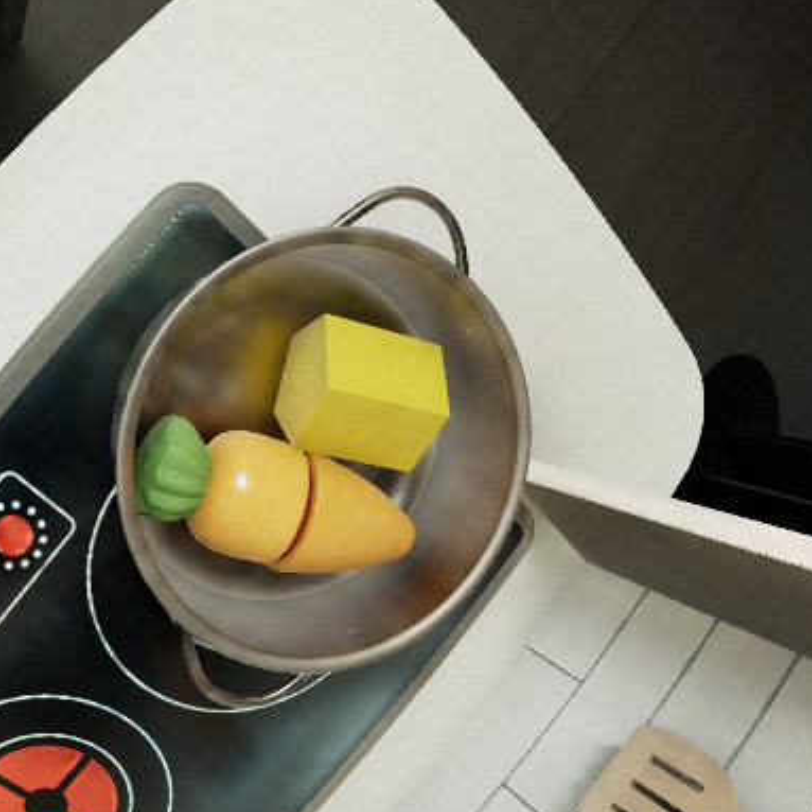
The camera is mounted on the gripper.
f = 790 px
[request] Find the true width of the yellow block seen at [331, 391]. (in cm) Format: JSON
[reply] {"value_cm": 5.4}
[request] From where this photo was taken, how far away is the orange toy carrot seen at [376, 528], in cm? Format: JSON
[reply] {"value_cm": 23.2}
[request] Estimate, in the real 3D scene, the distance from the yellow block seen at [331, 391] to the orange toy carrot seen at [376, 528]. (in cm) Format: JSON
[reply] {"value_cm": 4.6}
